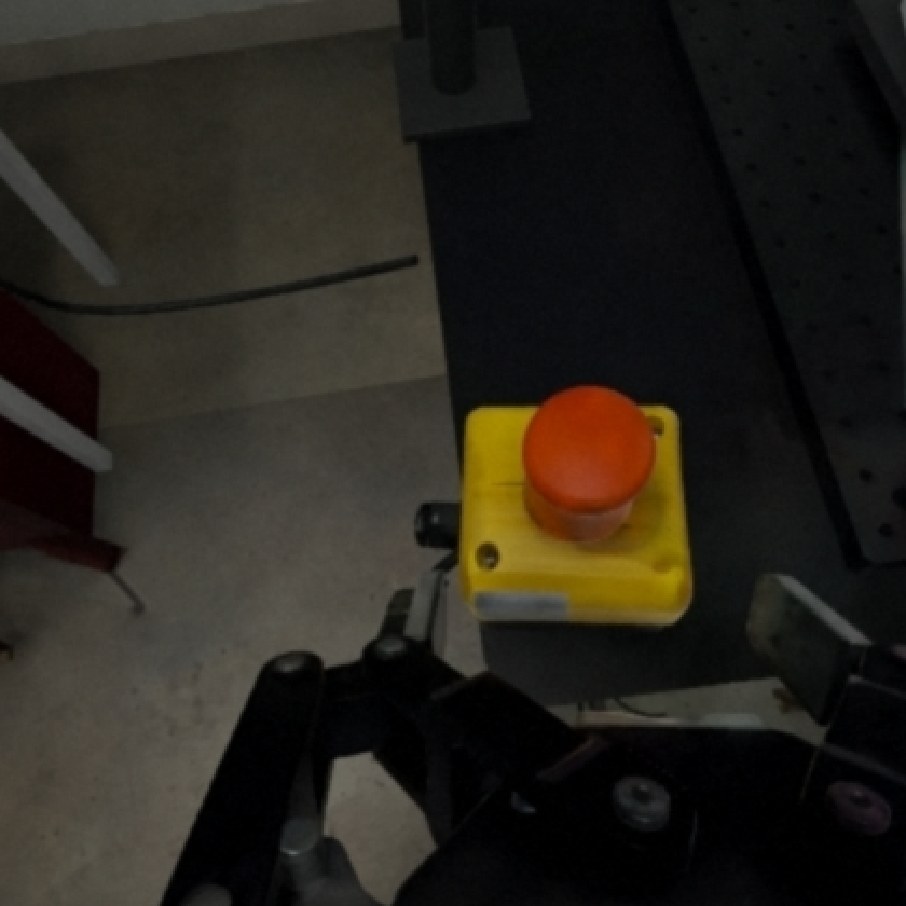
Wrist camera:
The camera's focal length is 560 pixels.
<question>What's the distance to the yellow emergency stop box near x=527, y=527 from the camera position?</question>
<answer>7.3 inches</answer>
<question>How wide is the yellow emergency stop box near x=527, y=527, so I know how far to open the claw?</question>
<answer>4.0 inches</answer>
